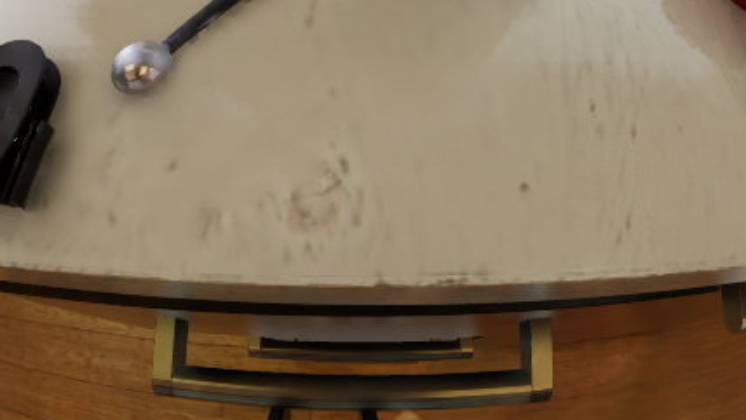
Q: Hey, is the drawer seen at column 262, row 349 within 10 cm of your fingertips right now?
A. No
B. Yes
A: A. No
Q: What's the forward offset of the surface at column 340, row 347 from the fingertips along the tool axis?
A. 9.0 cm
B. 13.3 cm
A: B. 13.3 cm
